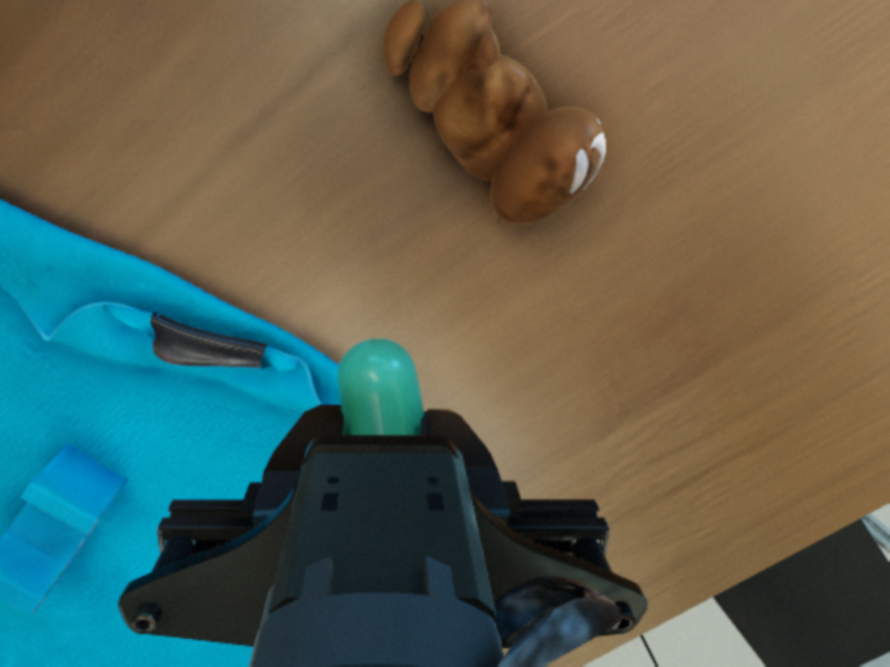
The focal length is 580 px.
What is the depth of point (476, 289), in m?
0.231
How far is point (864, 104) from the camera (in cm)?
20.8
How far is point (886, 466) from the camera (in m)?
0.253
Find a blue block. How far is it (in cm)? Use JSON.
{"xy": [47, 496], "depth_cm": 22.5}
